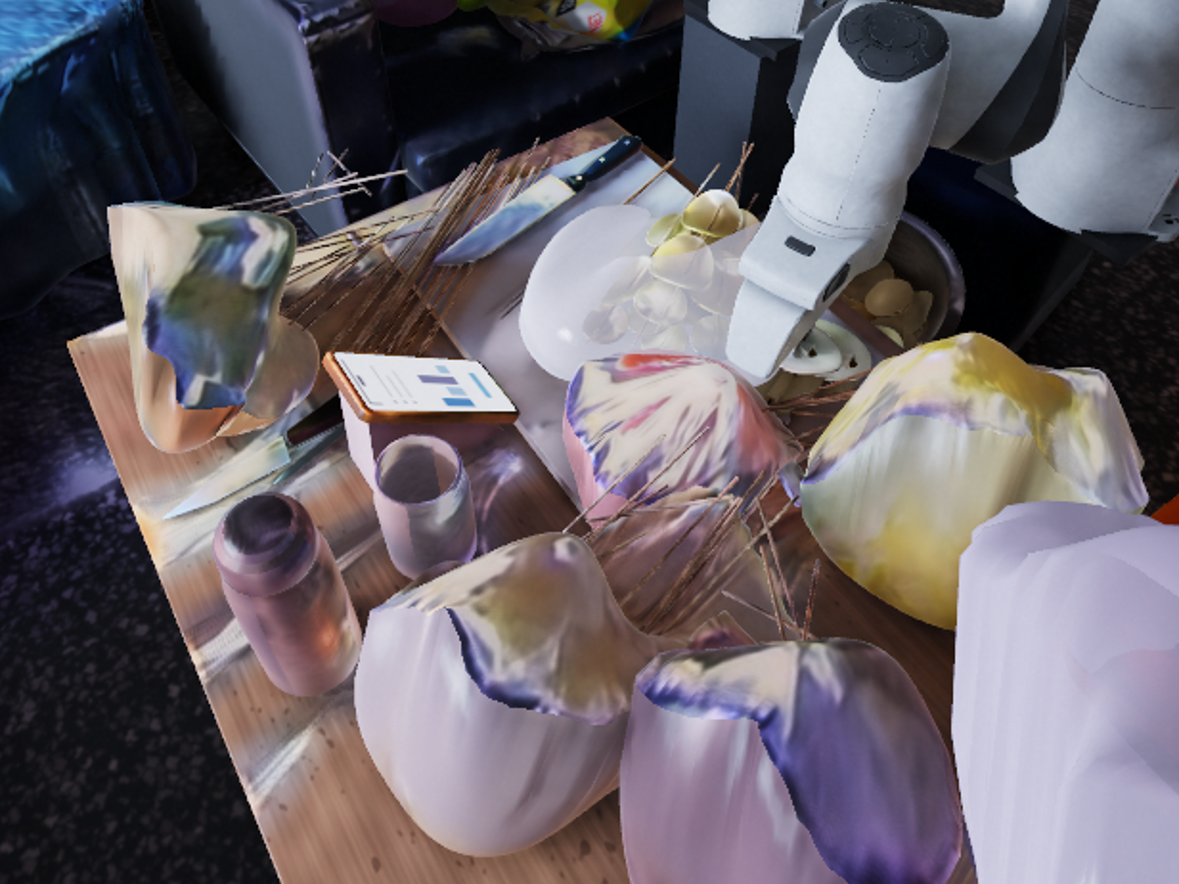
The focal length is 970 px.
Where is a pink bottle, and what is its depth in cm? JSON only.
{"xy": [276, 574], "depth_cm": 58.8}
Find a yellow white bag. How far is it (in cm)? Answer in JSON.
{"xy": [898, 540], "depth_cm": 67.9}
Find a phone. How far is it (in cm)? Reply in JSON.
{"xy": [372, 393], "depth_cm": 74.4}
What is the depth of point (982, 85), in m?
0.671
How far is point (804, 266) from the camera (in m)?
0.682
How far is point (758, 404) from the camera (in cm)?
78.4
